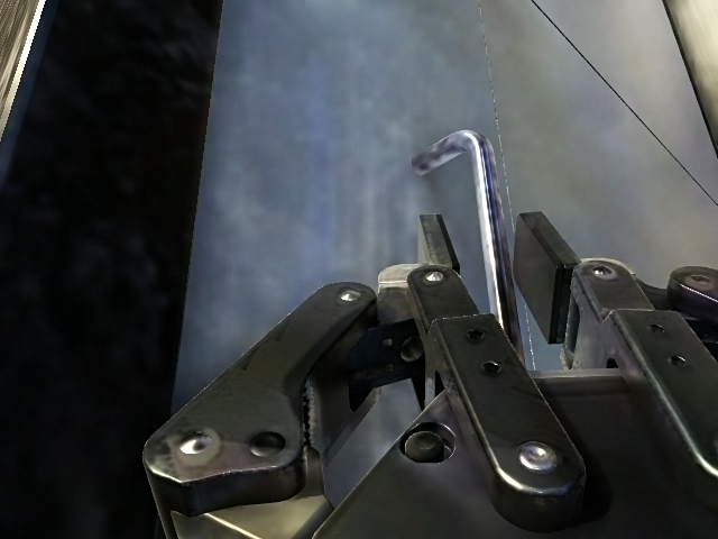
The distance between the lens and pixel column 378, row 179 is 19.6 cm.
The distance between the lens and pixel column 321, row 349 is 10.2 cm.
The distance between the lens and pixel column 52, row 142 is 10.6 cm.
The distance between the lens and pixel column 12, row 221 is 9.6 cm.
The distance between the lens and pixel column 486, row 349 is 9.2 cm.
